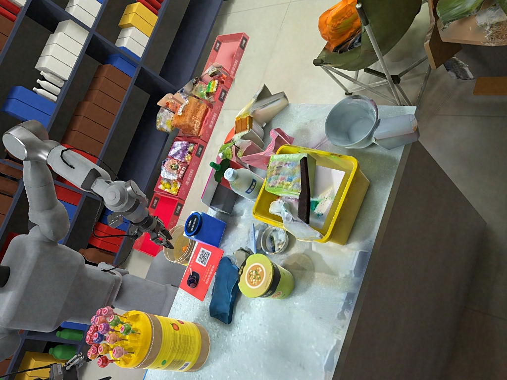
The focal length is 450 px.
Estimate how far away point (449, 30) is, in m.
1.498
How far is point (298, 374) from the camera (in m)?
1.049
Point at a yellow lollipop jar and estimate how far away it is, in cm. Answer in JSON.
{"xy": [171, 343], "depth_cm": 113.0}
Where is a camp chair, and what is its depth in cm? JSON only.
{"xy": [353, 40], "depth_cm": 189.5}
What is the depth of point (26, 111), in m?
2.474
